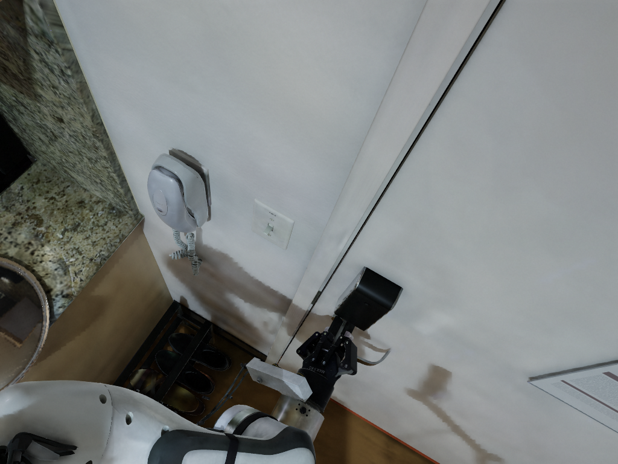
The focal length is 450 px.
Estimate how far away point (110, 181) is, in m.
0.913
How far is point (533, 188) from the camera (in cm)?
41.3
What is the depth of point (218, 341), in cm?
179.5
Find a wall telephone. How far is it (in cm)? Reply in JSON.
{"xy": [183, 172], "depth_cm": 65.2}
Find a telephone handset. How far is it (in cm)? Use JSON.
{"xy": [168, 211], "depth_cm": 69.4}
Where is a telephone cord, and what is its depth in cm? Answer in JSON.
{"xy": [190, 251], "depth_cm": 97.1}
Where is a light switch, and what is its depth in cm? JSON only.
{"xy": [268, 216], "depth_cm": 71.4}
